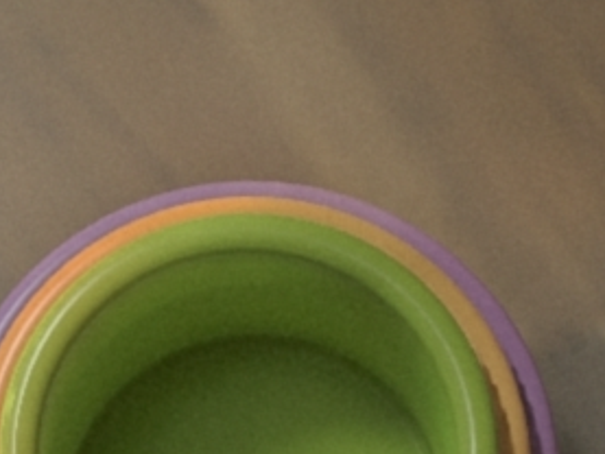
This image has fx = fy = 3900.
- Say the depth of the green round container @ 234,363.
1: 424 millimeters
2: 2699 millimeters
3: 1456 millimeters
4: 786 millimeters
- 1
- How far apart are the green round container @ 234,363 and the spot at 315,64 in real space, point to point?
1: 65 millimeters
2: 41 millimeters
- 2
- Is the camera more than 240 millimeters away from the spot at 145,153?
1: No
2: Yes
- 2
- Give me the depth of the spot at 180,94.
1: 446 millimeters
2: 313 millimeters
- 1
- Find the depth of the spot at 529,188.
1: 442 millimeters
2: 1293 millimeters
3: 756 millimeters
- 1
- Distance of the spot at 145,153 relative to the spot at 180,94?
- 8 millimeters
